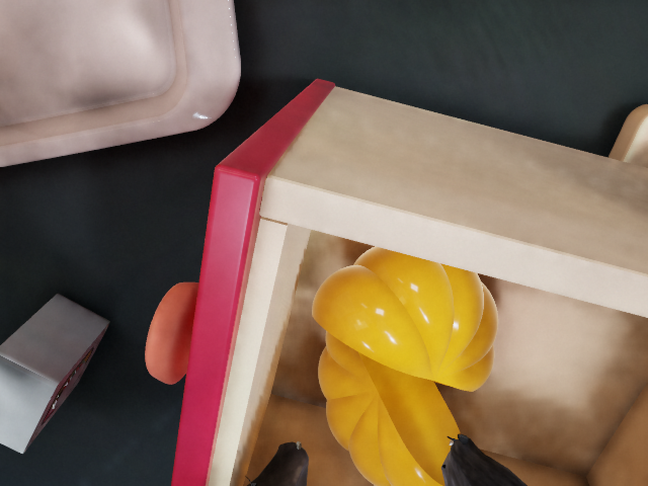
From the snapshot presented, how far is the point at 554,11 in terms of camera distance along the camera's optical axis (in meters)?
0.137

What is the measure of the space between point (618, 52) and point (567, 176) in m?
0.061

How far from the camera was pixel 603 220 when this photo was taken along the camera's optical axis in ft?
0.265

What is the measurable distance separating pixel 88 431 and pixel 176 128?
0.474ft

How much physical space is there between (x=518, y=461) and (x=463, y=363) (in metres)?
0.077

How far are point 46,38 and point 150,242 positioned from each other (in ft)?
0.224

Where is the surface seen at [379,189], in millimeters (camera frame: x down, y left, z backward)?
(-7, -7, -68)

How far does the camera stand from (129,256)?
0.587 feet

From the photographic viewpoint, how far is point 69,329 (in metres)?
0.176

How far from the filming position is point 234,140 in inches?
6.24

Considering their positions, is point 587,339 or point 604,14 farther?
point 587,339

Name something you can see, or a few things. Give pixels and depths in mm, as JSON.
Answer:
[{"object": "white rectangular block", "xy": [44, 358], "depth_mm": 161}]

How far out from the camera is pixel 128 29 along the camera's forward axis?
0.145m

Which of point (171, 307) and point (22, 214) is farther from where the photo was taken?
point (22, 214)

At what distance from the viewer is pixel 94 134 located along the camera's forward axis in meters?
0.147

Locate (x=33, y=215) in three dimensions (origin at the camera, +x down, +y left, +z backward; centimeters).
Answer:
(-0.9, 9.9, -17.5)

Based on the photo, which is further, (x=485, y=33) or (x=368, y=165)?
(x=485, y=33)

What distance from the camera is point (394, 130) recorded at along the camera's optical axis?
105 mm
